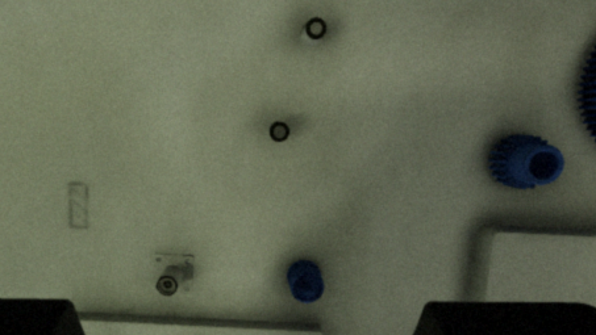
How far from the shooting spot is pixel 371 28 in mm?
199

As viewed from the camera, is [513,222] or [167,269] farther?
[513,222]

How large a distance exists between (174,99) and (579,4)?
168 millimetres

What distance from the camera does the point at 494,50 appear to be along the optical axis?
0.20 metres

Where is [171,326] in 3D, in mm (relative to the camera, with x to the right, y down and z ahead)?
(-54, 68, 194)

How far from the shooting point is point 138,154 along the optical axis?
0.19 m

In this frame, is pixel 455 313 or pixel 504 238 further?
pixel 504 238

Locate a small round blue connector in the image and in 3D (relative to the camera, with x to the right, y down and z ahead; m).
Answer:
(307, 281), at (0.003, 0.047, 0.192)

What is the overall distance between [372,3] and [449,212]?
0.305 feet

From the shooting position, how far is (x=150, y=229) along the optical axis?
7.78 inches

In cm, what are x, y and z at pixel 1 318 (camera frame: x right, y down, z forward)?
(-3.0, 1.5, 4.5)

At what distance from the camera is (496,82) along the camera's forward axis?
8.11 inches

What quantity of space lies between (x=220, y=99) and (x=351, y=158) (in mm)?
61

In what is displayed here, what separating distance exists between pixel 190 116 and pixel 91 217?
61mm

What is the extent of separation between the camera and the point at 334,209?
0.20m

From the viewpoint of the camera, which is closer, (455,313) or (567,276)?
(455,313)

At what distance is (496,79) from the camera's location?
0.21 m

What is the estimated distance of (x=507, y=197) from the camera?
21.2cm
